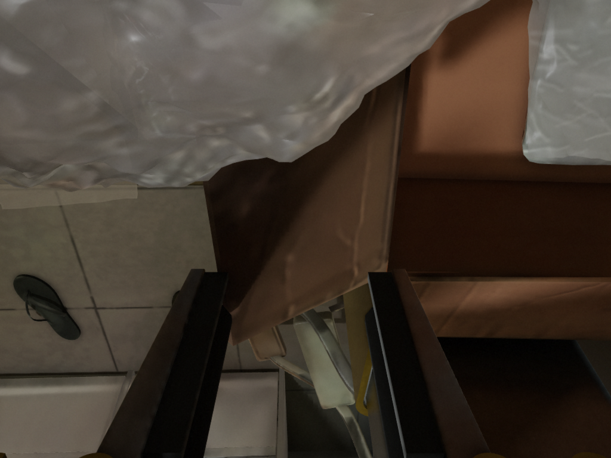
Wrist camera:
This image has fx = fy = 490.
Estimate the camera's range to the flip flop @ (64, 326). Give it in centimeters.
142.0 cm

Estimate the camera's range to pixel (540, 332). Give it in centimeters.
31.3 cm

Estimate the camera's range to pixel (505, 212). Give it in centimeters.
28.8 cm

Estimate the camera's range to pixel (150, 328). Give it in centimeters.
144.6 cm

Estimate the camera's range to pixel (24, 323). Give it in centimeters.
142.4 cm

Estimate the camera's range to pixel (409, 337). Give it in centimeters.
12.8 cm

